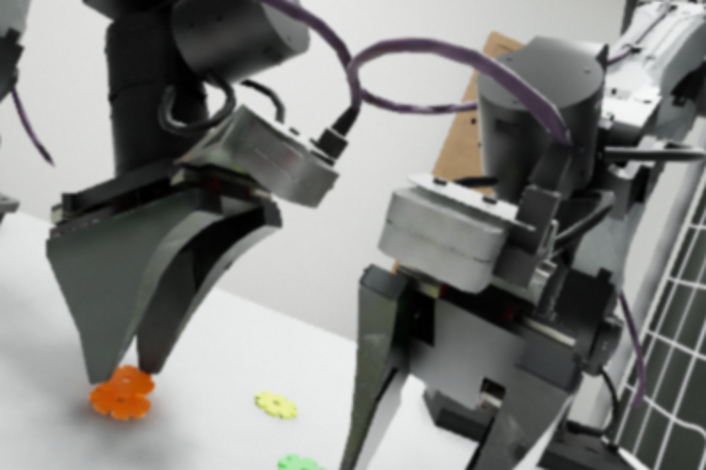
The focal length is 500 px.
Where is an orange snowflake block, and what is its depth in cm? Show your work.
Location: (117, 410)
Opposite edges: (89, 396), (147, 412)
Span in the image = √((147 - 89)² + (412 - 396)²) = 60 px
Physical span ≈ 3.1 cm
Distance from the camera = focal length · physical span / span in the image = 500 · 3.1 / 60 = 25.8 cm
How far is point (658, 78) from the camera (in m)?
0.348
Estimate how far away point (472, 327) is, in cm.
21.3
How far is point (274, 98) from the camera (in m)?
0.326
